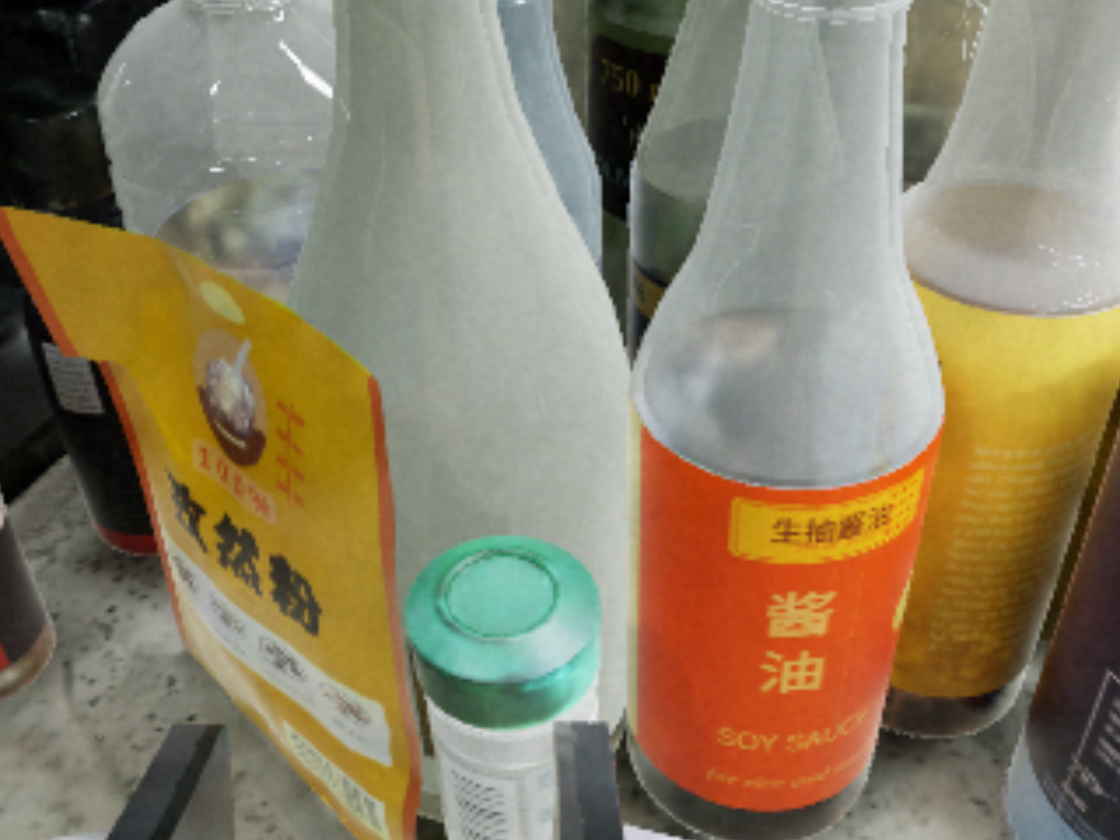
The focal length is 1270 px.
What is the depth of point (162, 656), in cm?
40.4
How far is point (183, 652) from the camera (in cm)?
40.5
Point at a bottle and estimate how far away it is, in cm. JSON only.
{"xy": [803, 250], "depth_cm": 23.9}
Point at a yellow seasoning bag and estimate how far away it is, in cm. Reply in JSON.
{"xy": [288, 533], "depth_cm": 29.0}
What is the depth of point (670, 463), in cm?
26.9
